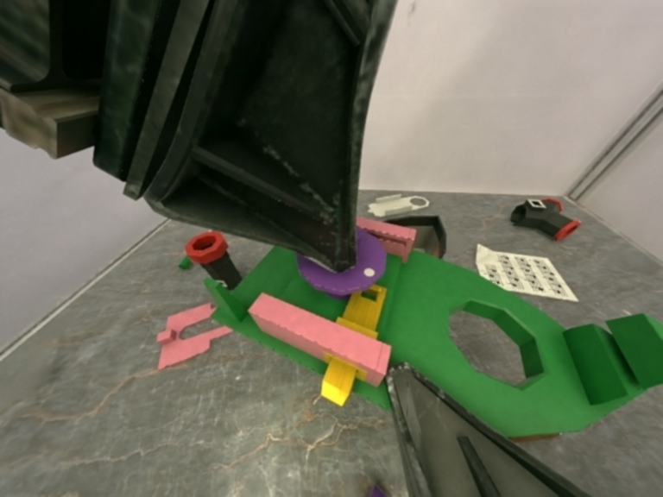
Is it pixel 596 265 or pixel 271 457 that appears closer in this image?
pixel 271 457

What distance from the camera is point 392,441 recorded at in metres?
0.215

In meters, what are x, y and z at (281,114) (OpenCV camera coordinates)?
(-0.014, -0.037, 0.054)

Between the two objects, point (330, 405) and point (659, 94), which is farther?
point (659, 94)

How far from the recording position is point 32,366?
0.285m

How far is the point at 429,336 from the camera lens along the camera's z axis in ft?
0.369

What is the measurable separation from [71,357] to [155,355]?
13.0 cm

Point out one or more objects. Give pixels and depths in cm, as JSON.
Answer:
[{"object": "off-white elongated plate", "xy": [390, 204], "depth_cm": 54.8}, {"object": "dark grey branching pipe", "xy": [552, 225], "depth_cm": 41.7}, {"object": "music sheet", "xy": [533, 275], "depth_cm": 36.2}, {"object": "pink flat looped plate", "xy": [175, 344], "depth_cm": 29.6}]

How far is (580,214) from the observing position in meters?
0.491

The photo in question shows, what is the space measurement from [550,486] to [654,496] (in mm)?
299

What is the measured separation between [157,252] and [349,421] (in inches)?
20.41

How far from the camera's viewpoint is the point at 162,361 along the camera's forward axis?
280 mm

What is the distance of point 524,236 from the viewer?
440mm

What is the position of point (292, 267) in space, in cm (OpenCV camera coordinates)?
(-3.1, 1.5, 15.3)

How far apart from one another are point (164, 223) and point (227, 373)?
0.536 m

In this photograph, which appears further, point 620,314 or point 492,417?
point 620,314

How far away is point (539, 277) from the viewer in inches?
14.11

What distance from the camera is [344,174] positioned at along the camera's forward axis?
6.5 centimetres
